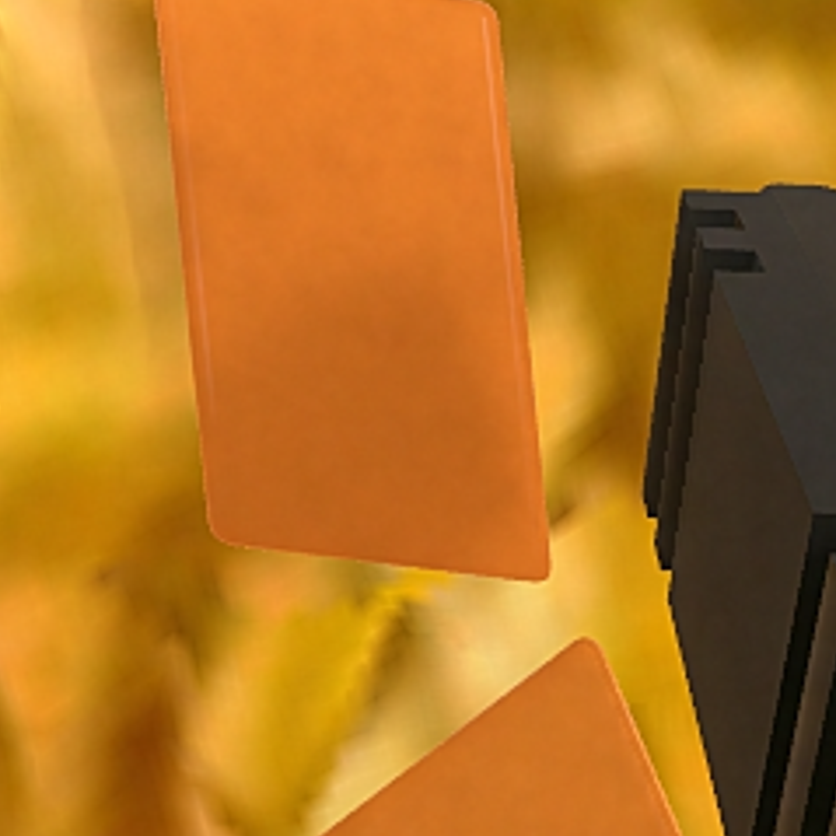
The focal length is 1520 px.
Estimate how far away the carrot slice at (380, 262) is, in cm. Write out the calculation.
Real span ≈ 1.9 cm
Opposite edges: (182, 282), (520, 249)
Span in the image = √((520 − 182)² + (282 − 249)²) = 340 px
Distance = focal length × real span / span in the image = 1520 × 1.9 / 340 = 8.5 cm
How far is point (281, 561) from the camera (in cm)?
9.7
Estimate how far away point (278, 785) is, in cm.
9.5
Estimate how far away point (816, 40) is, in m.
0.095
